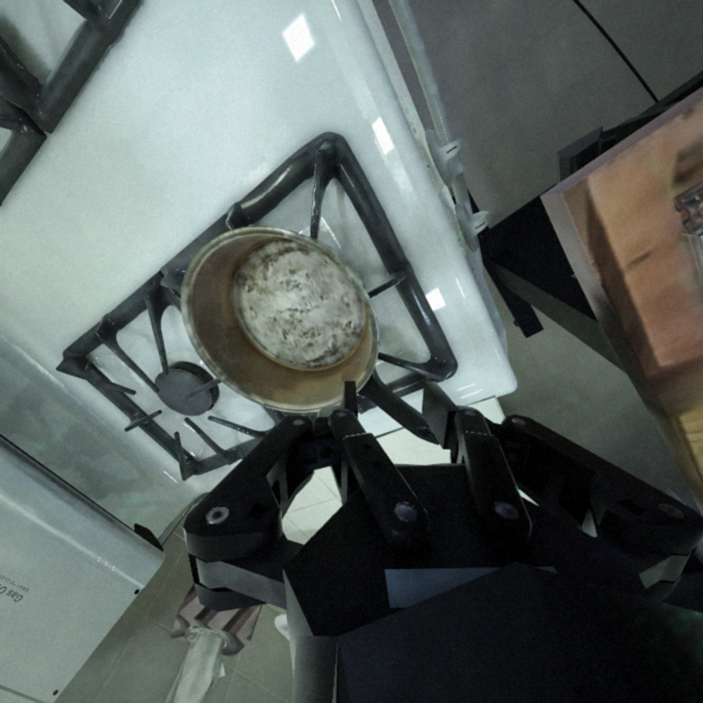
Where's the oven door handle located at <429, 81> relative to you, gripper frame, all three ways? Use centimeters.

right 7.1 / up 26.9 / forward 22.9

Does the ray from the fingers go within 3.5 cm of the spot at <292, 348>? Answer yes or no.

no

To get the tool pointing straight at the metal pot located at <243, 289>, which way do I go and by how much? Use centimeters.

left 12.3 / up 5.2

In the camera on the hand, the stove knob located at <465, 218> is how much up or down from the gripper center line? Use centimeters.

up 12.0

How far forward until the jaws are level with the burner grate located at <117, 320>? Use centimeters. Digits only.

19.1

Along the line the hand is pointing, how far ahead of the fingertips does the stove knob located at <465, 218> lie? Use centimeters. Digits only.

15.2

up or down in the picture so the gripper points at the burner grate located at <117, 320>

up

